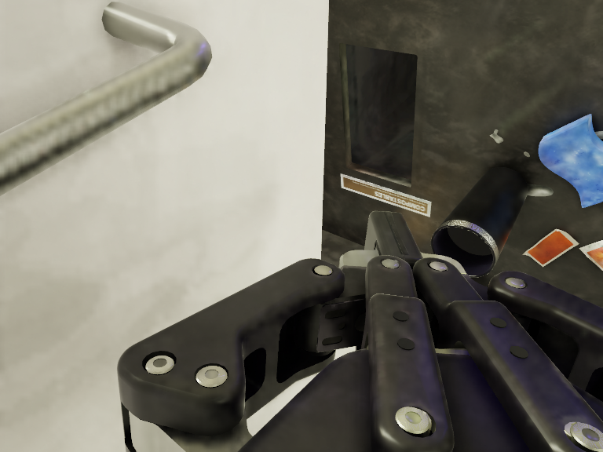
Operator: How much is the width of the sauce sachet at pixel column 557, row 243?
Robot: approx. 0.038 metres
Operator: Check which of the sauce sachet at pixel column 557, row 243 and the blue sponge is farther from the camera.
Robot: the sauce sachet
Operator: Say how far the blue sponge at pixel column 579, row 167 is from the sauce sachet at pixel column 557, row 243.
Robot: approx. 0.147 metres
